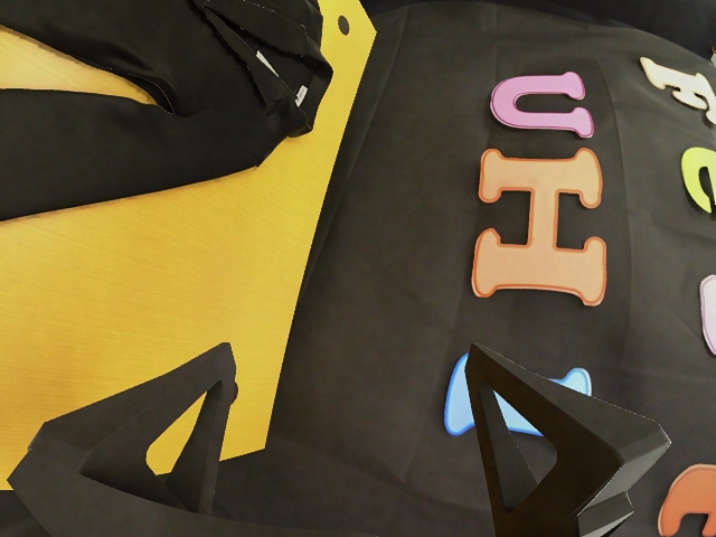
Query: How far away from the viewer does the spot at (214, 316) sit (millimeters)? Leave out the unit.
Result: 501
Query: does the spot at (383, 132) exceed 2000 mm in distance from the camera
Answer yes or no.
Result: no
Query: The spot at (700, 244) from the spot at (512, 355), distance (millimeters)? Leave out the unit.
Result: 556
